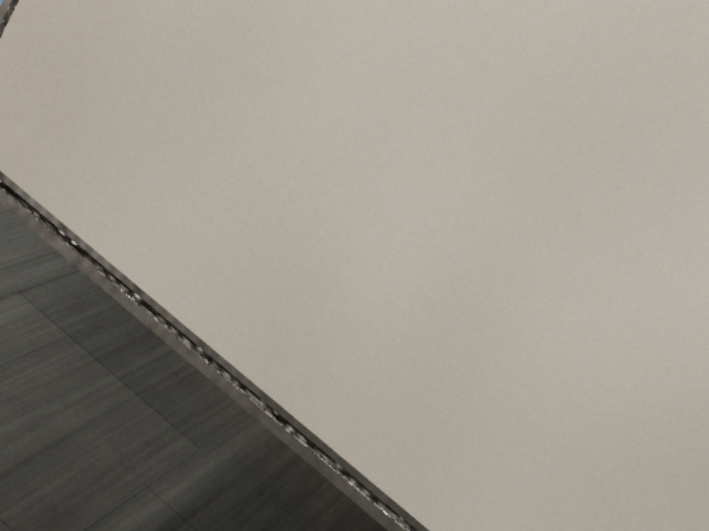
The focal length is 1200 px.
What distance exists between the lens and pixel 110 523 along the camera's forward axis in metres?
2.08

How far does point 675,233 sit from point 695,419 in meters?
0.18

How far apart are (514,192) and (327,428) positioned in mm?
333

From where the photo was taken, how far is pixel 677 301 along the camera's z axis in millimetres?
1111

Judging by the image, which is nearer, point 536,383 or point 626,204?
point 626,204

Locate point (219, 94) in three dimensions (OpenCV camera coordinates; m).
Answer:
(-0.140, -0.178, 1.248)

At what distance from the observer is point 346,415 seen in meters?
1.27

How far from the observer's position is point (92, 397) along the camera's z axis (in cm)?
232.7

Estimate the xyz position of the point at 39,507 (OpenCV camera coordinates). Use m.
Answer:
(-0.526, 0.404, 2.018)

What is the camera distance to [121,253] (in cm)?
133.7

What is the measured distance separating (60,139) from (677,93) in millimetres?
671

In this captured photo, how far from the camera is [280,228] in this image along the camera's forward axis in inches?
49.37

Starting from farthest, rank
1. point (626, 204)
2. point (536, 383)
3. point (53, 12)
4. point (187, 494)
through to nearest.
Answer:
1. point (187, 494)
2. point (53, 12)
3. point (536, 383)
4. point (626, 204)

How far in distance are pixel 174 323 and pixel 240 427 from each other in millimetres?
1210

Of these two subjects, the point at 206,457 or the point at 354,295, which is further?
the point at 206,457

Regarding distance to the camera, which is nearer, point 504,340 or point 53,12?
point 504,340

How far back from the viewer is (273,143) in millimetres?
1236

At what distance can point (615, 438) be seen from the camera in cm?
116.3

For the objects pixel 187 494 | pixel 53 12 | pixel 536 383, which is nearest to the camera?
pixel 536 383

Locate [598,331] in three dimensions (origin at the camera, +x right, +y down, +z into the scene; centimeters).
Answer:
(23.4, 6.4, 114.7)

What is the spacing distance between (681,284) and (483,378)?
221 millimetres

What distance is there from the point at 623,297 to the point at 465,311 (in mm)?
158

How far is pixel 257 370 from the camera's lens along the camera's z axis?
130.1cm
